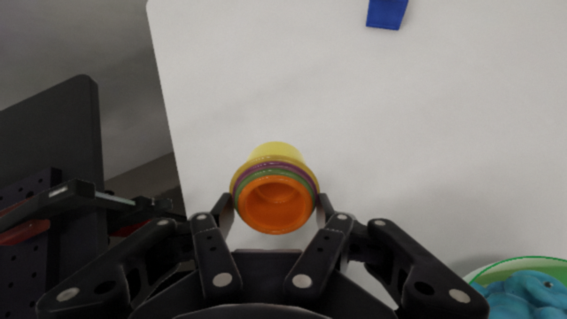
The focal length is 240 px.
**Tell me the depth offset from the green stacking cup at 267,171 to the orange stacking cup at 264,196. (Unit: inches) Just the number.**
1.6

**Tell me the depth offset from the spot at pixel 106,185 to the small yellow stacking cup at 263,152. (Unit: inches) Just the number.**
-38.2

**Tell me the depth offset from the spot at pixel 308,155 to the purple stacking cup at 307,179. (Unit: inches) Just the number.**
-7.4

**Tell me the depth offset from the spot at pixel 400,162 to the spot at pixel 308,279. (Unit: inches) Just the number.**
-9.4

